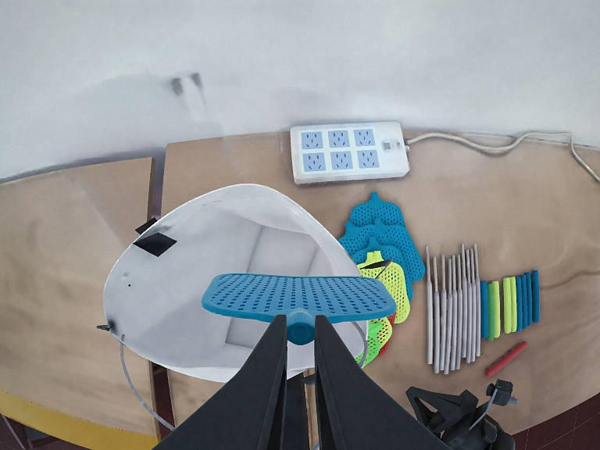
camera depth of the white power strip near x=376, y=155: 0.484m.
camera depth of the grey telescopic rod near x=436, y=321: 0.455m.
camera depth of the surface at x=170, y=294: 0.312m.
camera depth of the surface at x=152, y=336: 0.274m.
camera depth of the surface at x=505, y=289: 0.458m.
